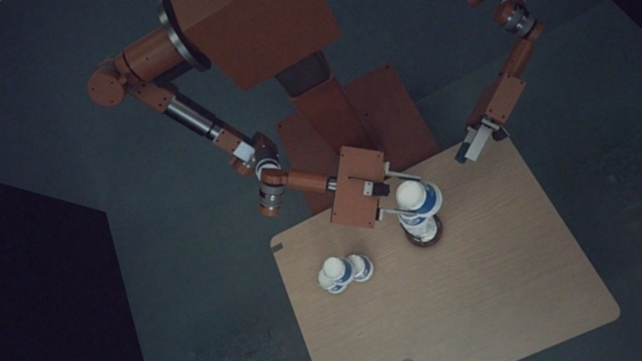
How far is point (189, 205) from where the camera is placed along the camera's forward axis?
2.32 m

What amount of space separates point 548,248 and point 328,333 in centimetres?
65.5

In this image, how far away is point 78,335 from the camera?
1884 millimetres

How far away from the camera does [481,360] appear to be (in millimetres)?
1197

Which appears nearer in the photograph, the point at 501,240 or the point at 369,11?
the point at 501,240

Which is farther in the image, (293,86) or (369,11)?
(369,11)

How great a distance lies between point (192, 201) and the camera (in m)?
2.32

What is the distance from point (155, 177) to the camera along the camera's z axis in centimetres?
243.5

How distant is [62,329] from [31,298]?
173 mm

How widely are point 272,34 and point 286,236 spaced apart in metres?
0.70

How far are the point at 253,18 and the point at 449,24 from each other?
1506 mm

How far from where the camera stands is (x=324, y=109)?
4.382 ft

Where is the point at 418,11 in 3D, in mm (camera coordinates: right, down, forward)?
(473, -821, 2212)

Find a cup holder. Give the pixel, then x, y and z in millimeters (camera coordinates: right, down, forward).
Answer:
(435, 239), at (328, 169, 1304)

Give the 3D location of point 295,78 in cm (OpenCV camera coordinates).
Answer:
(-6.5, -26.2, 116.3)

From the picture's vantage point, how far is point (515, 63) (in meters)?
0.92

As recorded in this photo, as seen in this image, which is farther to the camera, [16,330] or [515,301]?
[16,330]

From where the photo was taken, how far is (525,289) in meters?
1.21
